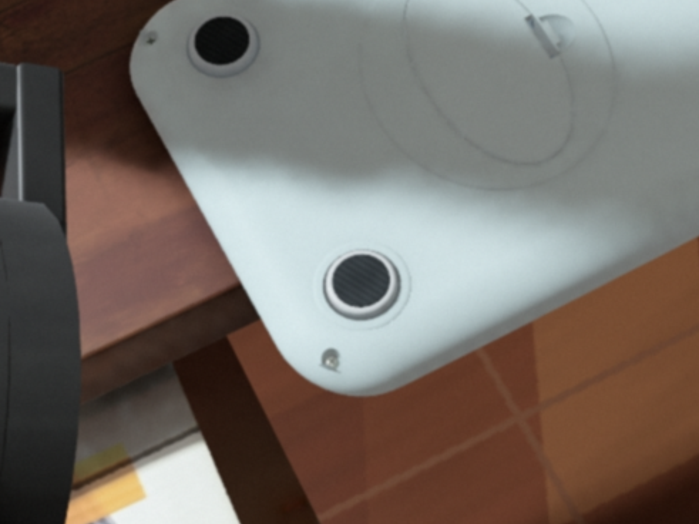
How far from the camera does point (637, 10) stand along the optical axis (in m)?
0.661

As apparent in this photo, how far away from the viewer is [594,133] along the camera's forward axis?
0.645 meters

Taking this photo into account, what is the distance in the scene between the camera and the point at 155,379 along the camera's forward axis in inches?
26.79

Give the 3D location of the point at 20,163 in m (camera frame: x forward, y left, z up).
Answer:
(0.321, 0.045, 0.013)

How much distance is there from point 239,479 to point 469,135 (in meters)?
0.189

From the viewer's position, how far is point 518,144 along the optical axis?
64.4cm

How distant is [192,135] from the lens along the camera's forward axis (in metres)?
0.656

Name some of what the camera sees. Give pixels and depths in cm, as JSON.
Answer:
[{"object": "white panel", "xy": [467, 33], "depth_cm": 66.1}]

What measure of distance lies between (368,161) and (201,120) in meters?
0.049

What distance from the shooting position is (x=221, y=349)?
31.75 inches

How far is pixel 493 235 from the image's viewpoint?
0.634m

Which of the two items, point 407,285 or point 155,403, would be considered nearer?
point 407,285

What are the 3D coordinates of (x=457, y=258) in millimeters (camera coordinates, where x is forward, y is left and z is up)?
(632, -29, 1)

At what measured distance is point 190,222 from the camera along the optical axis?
2.165 ft

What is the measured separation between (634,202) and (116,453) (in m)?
0.165

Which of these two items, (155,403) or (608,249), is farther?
(155,403)

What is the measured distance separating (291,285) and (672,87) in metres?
0.121
